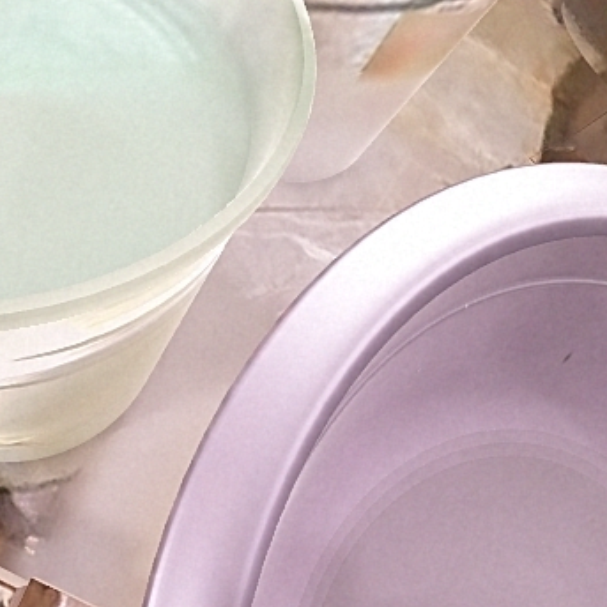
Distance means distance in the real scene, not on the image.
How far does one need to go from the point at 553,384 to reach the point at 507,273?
11.9 cm

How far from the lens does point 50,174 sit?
12.36 inches

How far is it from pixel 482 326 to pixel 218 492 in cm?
16.2

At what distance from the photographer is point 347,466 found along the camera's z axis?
1.012 ft

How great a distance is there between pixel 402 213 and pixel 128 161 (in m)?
0.16

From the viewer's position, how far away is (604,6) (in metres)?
0.72

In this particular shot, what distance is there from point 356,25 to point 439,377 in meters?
0.30

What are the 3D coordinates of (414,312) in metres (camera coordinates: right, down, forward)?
(0.035, 0.002, 0.216)

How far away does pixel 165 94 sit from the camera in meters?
0.35

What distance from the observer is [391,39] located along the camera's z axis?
1.678 ft

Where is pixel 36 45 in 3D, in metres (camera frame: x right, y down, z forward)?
(-0.135, -0.144, 0.341)

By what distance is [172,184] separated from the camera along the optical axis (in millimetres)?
333

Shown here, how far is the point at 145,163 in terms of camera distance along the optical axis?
1.092ft

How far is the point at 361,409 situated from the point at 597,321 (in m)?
0.13

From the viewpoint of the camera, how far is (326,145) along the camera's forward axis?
66.3cm

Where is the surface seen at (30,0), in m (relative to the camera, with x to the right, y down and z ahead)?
(-0.143, -0.177, 0.352)

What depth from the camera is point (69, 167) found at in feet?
1.05
